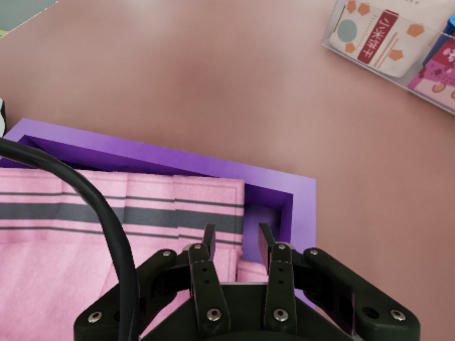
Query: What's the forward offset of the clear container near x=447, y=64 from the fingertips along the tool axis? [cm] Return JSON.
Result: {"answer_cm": 15.5}
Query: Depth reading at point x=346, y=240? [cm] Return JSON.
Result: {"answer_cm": 24.7}
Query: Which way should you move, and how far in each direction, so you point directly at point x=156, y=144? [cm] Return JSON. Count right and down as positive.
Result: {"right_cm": -11.5, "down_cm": -6.8}
